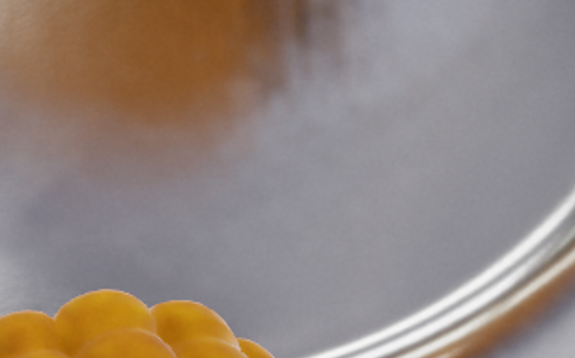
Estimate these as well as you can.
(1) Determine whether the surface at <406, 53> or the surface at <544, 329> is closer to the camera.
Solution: surface at <406, 53>
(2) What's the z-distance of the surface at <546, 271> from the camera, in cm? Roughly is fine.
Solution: 18
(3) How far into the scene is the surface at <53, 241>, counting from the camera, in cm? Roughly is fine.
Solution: 17
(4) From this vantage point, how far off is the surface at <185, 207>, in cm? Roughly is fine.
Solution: 17
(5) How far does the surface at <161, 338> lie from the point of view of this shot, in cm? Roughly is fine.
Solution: 14
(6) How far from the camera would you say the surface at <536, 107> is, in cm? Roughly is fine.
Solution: 16
